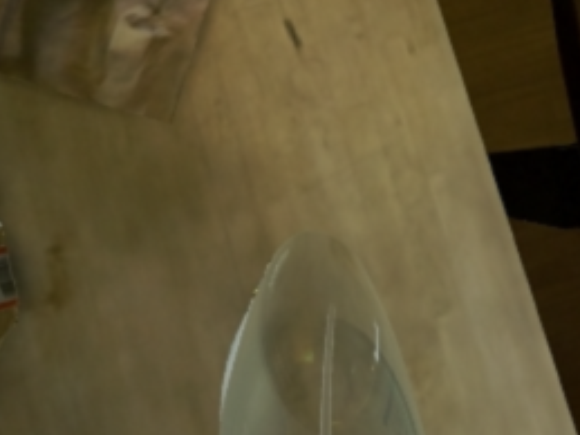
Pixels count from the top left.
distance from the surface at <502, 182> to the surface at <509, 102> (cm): 48.6
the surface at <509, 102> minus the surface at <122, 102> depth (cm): 87.4
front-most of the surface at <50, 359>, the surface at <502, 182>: surface at <50, 359>
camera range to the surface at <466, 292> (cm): 38.1
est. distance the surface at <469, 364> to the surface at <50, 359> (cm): 27.0
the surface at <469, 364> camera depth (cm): 38.5
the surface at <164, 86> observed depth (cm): 37.2
